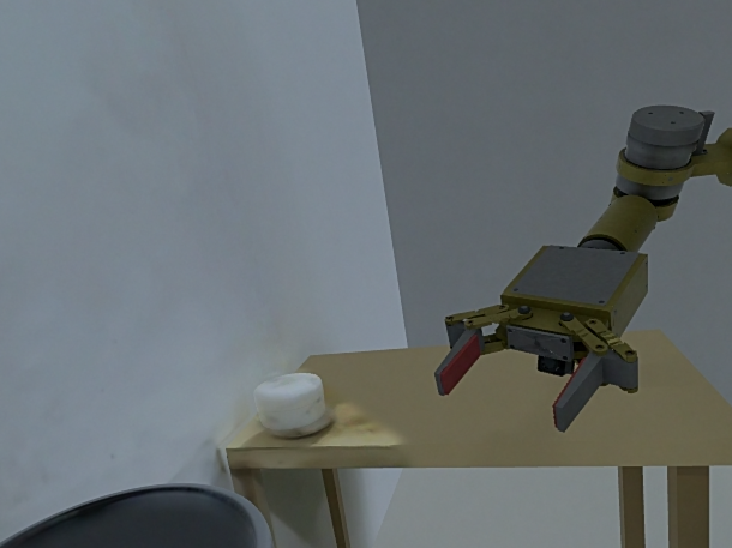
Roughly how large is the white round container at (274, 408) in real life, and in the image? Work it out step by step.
True size ~ 12.9 cm
Edge pixels: (256, 410), (323, 393)
Size in pixels = sqrt((323 - 256)**2 + (410 - 393)**2) = 69 px
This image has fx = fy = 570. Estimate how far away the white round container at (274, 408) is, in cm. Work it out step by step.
Depth = focal length * true size / size in pixels = 570 * 12.9 / 69 = 106.6 cm
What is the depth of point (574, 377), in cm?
40.0
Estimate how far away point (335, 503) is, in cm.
150.7
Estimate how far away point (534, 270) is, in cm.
51.7
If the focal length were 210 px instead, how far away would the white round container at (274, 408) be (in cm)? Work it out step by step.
Depth = focal length * true size / size in pixels = 210 * 12.9 / 69 = 39.3 cm
